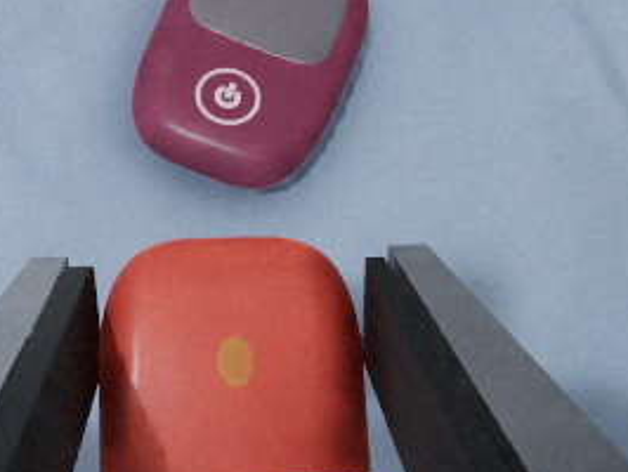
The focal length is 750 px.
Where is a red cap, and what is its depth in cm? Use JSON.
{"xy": [225, 348], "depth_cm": 7.5}
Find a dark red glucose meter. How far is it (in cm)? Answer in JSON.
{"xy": [251, 93], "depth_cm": 19.4}
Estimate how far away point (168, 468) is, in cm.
7.3
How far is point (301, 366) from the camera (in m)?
0.076
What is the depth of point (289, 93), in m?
0.195
